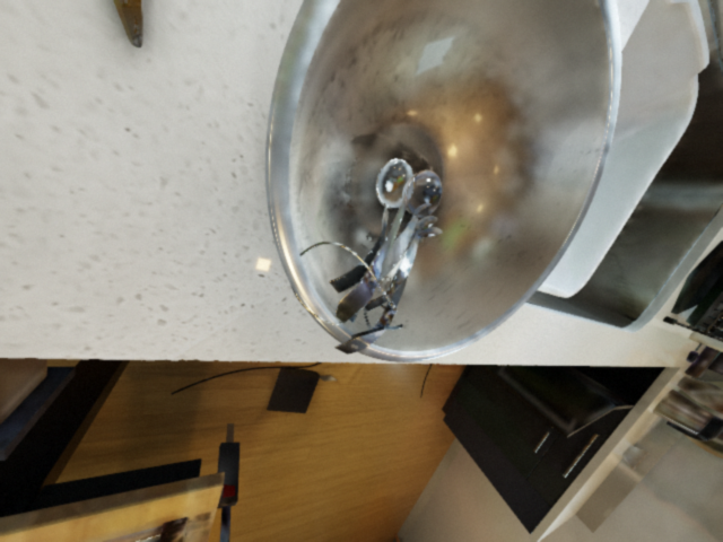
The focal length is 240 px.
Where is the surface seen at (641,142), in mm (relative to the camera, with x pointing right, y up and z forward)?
(486, 223, 413)

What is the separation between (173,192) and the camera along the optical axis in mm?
129

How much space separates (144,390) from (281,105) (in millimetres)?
1490

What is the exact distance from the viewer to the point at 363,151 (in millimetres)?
160

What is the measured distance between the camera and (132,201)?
124 millimetres

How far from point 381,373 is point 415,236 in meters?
1.686

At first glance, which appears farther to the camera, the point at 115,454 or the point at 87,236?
the point at 115,454

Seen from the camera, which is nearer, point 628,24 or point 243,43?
point 243,43

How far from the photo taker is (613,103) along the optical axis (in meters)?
0.128

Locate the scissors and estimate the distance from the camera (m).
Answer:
(133, 31), 0.098 m

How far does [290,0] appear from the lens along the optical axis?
119mm

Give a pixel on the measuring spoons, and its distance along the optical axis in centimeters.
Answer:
[400, 182], 16.7 centimeters

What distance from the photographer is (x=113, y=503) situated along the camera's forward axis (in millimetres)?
388

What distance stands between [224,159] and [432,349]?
165 mm

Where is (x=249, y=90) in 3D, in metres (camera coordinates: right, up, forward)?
(-0.060, 0.095, 0.126)

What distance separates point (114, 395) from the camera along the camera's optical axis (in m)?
1.021

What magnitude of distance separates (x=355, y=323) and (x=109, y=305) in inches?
5.59

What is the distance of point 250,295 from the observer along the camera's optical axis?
16.7cm
